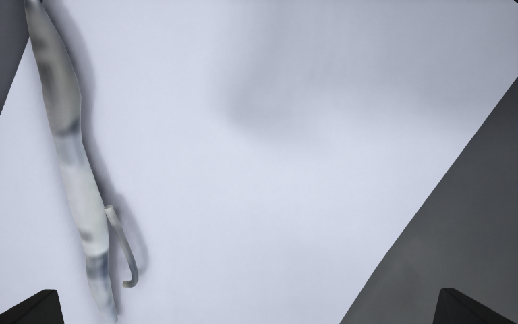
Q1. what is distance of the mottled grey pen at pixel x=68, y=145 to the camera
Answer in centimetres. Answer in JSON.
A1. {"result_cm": 16.7}

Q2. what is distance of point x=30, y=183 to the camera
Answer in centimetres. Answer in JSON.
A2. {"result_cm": 18.2}

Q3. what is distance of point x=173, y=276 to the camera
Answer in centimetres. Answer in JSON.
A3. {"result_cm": 20.4}

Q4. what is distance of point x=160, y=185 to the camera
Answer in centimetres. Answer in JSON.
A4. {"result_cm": 18.8}

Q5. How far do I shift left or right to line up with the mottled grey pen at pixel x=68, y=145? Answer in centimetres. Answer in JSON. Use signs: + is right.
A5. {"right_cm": -6.4}

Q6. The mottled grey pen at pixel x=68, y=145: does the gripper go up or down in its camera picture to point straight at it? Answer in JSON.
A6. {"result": "up"}

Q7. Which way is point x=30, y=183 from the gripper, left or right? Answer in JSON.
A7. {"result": "left"}

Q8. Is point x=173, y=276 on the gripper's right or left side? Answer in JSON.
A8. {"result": "left"}

